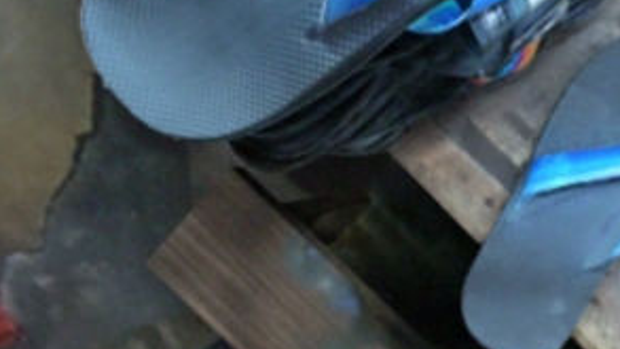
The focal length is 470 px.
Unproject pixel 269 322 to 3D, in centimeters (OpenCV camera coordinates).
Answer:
(-3.8, 17.8, 58.0)

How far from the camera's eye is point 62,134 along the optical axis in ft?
4.272

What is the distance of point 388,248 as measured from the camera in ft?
3.352

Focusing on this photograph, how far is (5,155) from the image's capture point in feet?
4.452

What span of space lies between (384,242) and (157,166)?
545 millimetres

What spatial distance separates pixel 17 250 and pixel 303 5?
1357mm

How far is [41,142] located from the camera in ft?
4.338

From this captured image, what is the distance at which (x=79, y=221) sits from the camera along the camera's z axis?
129.4 centimetres

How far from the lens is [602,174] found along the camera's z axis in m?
0.268

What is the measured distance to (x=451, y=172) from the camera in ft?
1.106

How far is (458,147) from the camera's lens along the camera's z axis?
1.100ft

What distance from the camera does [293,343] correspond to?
0.569 m

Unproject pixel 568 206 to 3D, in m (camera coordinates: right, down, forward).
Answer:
(0.179, 0.021, 0.288)

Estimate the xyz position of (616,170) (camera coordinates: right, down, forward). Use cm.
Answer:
(20.3, -0.4, 26.7)
